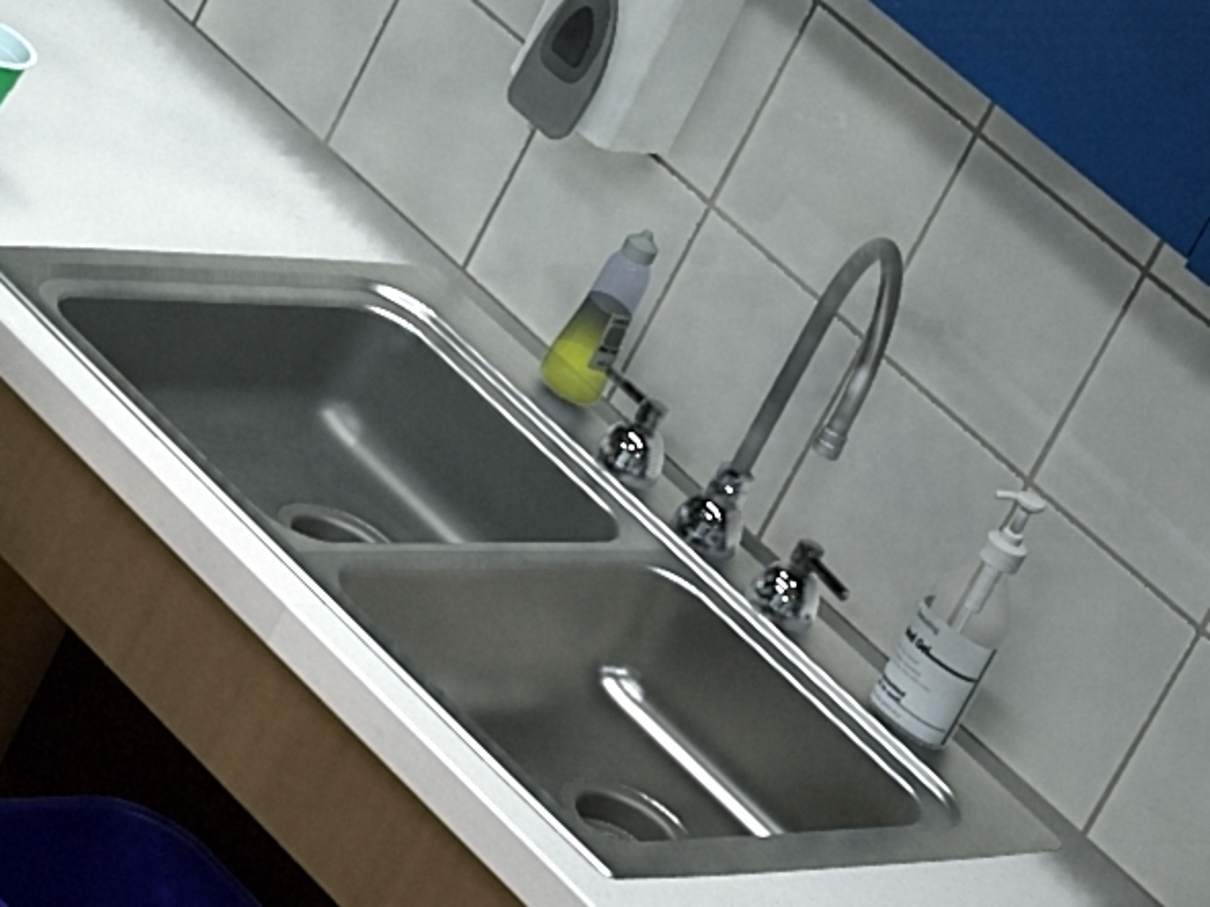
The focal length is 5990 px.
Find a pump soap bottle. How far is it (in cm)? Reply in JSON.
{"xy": [936, 684], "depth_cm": 473.4}
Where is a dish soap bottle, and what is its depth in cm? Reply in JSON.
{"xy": [570, 373], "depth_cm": 504.5}
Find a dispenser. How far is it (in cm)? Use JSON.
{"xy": [578, 60], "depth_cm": 499.7}
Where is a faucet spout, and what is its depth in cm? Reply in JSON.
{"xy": [764, 426], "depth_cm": 487.7}
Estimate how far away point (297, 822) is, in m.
4.50
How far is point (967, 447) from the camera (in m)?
4.84
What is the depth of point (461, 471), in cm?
502.5
